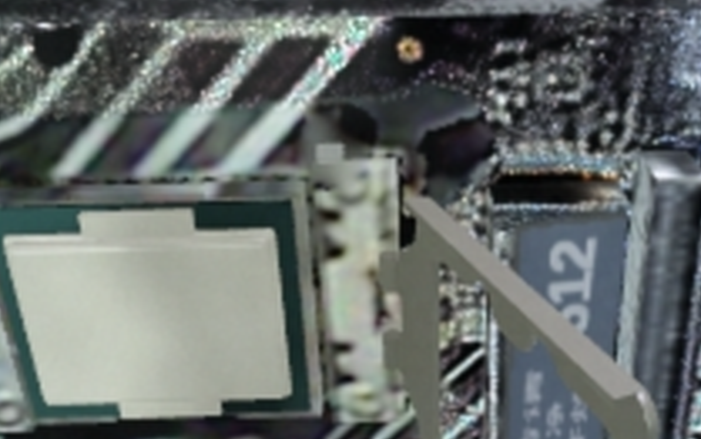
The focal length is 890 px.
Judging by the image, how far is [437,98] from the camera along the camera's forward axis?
12.8 centimetres

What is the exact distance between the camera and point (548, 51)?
0.12 meters

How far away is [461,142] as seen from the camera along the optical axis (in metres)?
0.13

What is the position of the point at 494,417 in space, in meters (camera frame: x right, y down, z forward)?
(0.023, 0.032, 0.140)

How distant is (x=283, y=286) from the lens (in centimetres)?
13.7

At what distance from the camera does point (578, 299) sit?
0.13m

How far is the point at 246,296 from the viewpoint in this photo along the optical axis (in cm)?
13.4

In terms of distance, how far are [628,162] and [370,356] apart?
1.99 inches

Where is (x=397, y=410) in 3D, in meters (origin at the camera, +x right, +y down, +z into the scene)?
(0.008, 0.032, 0.148)

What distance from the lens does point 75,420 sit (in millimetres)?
150

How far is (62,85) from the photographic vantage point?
0.426 feet

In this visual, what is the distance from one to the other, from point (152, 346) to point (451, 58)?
6.2 centimetres

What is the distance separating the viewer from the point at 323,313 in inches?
5.53

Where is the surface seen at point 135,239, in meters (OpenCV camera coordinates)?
(-0.031, 0.003, 0.133)
